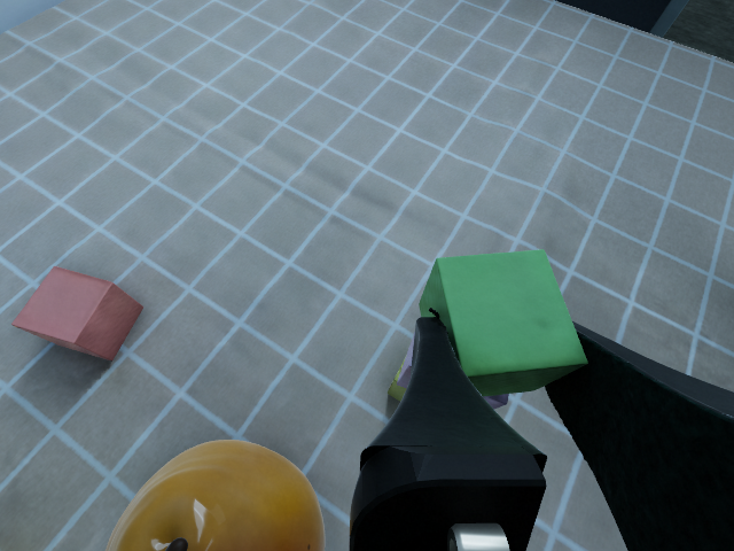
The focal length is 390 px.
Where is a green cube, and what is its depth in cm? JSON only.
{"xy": [485, 295], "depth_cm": 10.7}
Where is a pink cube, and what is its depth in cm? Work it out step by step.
Position in the image: (88, 310)
Edges: (64, 346), (94, 276)
Span in pixels = sqrt((94 - 64)^2 + (346 - 276)^2) = 76 px
Actual span: about 3.8 cm
Depth = focal length * actual span / span in pixels = 390 * 3.8 / 76 = 19.5 cm
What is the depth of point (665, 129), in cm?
31.3
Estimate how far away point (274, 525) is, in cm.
12.9
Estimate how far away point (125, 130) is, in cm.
29.2
